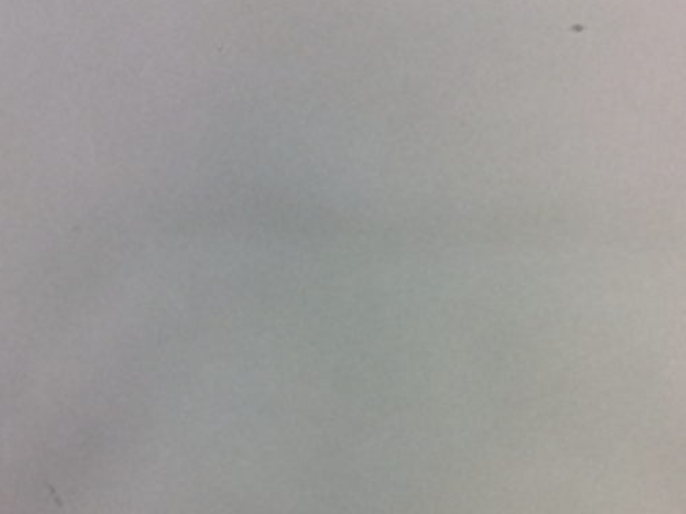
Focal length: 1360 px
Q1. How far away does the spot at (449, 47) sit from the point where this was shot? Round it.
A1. 34cm

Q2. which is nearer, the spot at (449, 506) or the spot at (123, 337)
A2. the spot at (449, 506)

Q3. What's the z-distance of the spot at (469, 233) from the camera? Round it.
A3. 29cm

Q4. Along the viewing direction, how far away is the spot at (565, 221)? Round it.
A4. 29cm

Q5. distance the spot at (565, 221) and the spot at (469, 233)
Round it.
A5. 2cm

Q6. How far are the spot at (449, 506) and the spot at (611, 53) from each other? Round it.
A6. 13cm

